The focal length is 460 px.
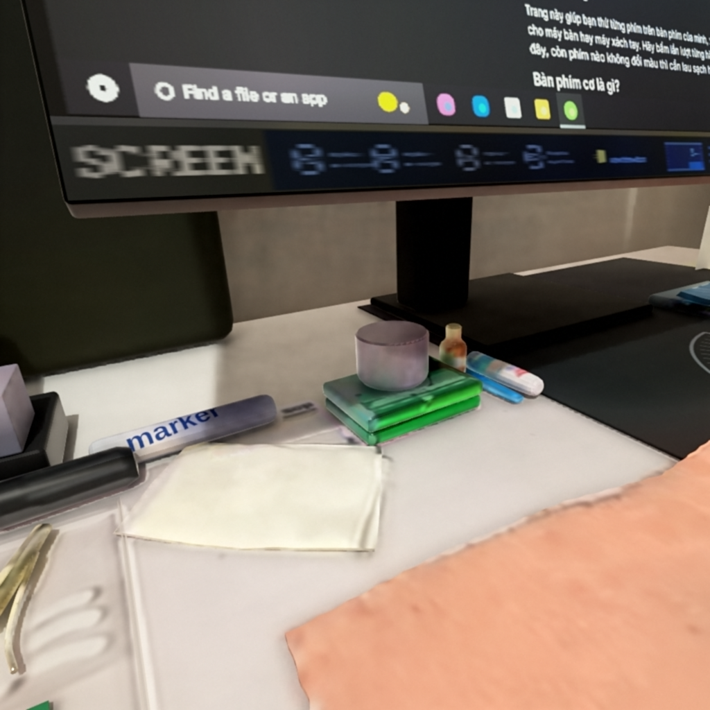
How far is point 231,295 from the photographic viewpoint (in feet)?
1.668

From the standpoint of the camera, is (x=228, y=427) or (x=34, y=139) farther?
(x=34, y=139)

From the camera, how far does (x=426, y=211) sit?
0.403m

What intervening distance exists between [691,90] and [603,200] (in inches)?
23.82

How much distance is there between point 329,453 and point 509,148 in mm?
163

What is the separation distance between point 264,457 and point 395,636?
0.390ft

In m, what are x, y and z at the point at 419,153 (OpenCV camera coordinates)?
(0.019, -0.061, 0.139)

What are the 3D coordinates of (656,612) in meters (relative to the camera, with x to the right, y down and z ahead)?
(0.097, 0.082, 0.146)

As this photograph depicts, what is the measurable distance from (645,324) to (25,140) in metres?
0.504

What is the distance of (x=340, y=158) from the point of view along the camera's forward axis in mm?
128

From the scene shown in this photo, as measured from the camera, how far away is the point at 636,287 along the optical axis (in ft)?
1.714

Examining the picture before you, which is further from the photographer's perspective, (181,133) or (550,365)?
(550,365)

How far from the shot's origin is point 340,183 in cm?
12.8

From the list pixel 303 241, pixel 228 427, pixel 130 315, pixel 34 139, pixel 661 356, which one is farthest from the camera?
pixel 303 241

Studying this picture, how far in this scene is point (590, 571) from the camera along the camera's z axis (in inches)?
6.37

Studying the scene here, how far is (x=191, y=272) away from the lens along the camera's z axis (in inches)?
15.04

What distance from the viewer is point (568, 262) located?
2.419 ft
